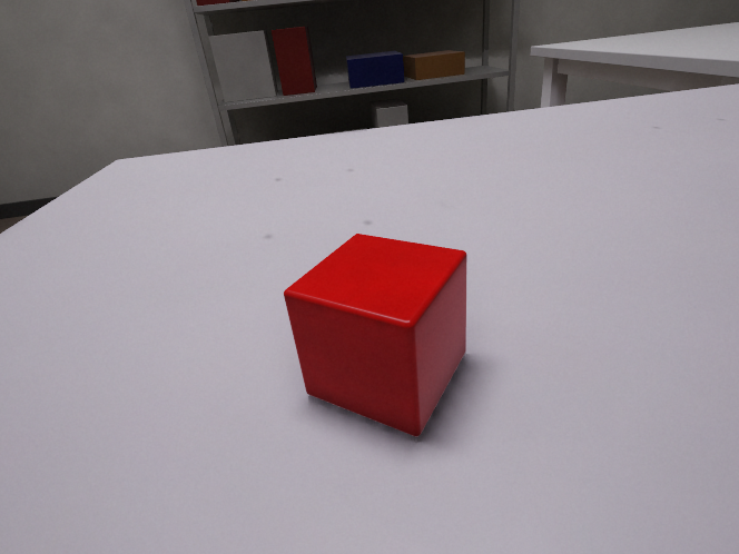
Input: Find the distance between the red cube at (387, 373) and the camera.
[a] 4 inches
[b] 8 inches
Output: [a]
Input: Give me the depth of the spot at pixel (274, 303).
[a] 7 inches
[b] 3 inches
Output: [a]
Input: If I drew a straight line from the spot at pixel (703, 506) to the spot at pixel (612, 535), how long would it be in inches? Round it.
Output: 1 inch.
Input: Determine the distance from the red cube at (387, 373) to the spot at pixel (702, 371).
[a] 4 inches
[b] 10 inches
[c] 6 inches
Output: [a]
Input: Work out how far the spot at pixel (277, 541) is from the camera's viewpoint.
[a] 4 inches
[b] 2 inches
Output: [a]
